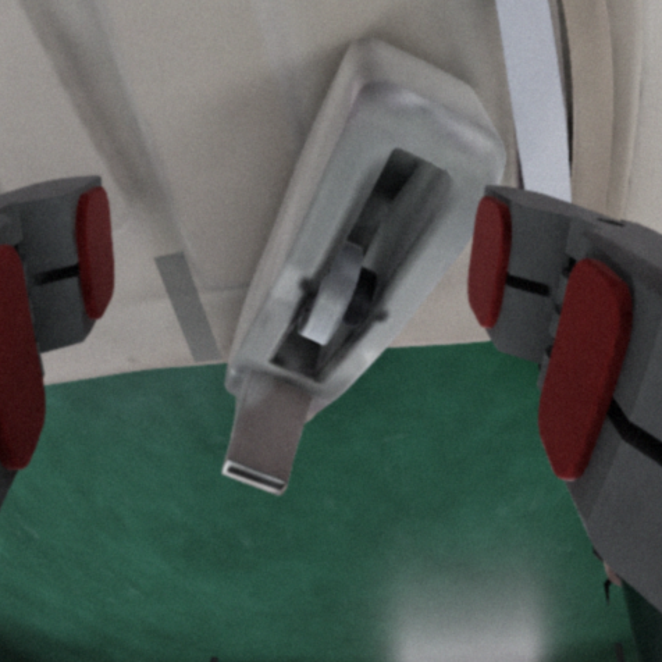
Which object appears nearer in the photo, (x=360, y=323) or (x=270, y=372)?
(x=360, y=323)

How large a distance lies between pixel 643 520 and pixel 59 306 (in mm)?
114

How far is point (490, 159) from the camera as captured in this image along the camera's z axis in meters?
0.160

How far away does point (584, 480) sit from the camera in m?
0.065

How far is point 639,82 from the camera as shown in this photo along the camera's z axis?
0.698 feet

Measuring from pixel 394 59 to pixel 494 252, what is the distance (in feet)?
0.385

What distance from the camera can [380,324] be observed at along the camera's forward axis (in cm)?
21.5

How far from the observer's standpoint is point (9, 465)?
0.194ft

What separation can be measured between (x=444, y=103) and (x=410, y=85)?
13 mm

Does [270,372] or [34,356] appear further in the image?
[270,372]

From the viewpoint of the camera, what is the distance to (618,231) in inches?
3.12

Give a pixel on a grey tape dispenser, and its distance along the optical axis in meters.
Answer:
(430, 146), 0.158 meters

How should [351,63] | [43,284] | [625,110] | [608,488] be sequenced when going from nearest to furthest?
[608,488]
[43,284]
[351,63]
[625,110]

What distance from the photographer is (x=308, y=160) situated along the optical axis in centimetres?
22.1

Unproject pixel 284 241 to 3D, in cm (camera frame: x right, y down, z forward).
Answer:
(-1.9, -3.8, 21.7)

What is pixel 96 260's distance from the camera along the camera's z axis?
11.3 centimetres

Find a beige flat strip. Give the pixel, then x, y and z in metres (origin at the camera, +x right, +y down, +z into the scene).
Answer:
(595, 49), at (0.122, -0.129, 0.192)

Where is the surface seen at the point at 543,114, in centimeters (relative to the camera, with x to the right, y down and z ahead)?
(9.9, -10.0, 21.2)

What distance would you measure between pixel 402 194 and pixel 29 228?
6.73 inches
